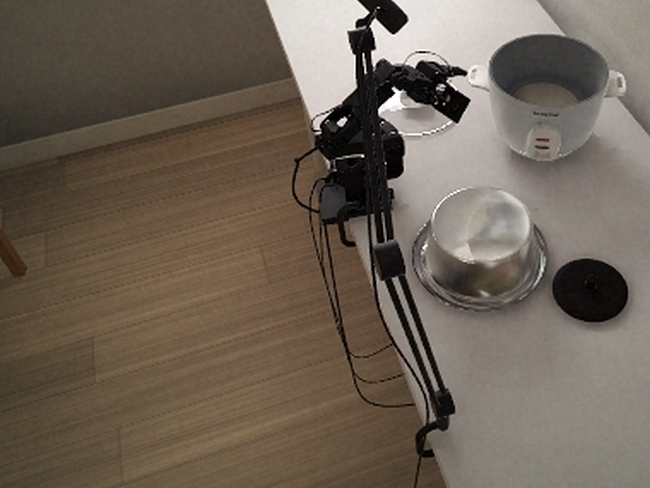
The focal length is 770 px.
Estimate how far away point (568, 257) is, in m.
1.296
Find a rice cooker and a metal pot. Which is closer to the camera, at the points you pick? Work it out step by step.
Rice cooker: at (546, 71), depth ~ 150.0 cm
Metal pot: at (474, 257), depth ~ 118.1 cm
Compare the depths: 118.1 < 150.0
Answer: metal pot
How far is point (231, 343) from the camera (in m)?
2.052
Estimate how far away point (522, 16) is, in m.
1.791
